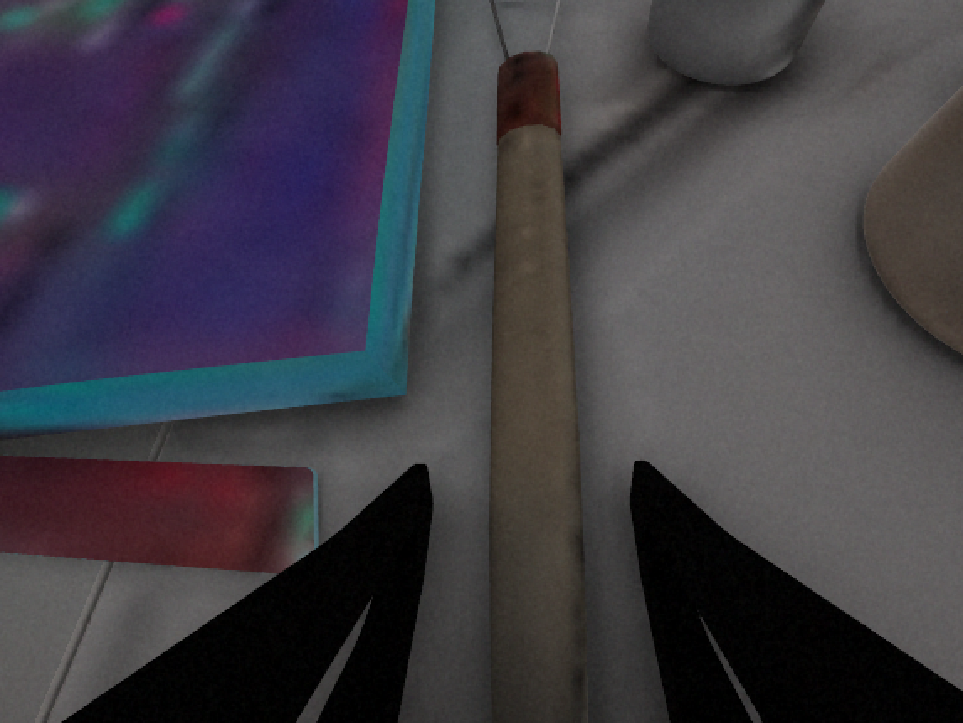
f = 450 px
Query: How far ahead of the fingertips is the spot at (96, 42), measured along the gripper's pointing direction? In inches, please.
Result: about 3.6 inches
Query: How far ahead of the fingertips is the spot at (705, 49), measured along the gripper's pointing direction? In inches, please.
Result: about 4.5 inches
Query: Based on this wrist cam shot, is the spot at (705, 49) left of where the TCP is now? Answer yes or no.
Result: no
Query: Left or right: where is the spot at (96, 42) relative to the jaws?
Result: left
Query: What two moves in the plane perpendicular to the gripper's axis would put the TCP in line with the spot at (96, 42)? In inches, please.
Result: 5.4 inches left and 3.8 inches up
